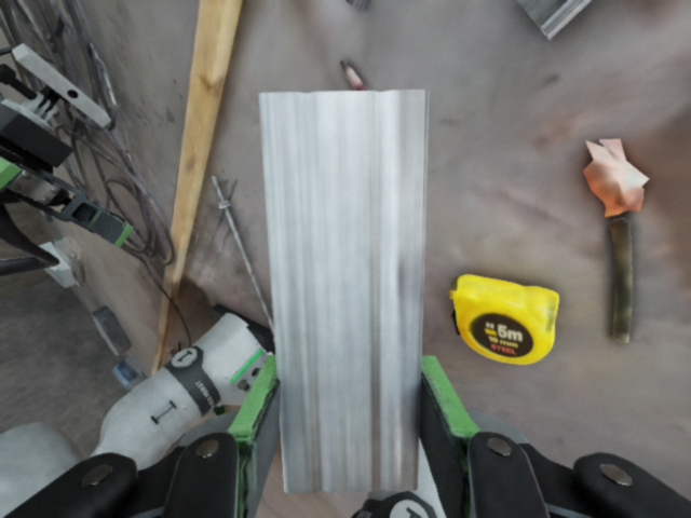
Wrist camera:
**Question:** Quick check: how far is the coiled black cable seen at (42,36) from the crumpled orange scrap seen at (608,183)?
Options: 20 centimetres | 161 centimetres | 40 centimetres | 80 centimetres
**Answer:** 80 centimetres

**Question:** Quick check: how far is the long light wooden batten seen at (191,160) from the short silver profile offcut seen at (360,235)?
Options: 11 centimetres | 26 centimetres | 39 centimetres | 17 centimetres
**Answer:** 39 centimetres

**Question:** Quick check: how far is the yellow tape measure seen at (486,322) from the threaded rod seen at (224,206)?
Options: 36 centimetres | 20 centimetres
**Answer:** 36 centimetres

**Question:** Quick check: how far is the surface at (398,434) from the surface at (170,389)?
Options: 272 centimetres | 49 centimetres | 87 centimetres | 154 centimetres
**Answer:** 49 centimetres

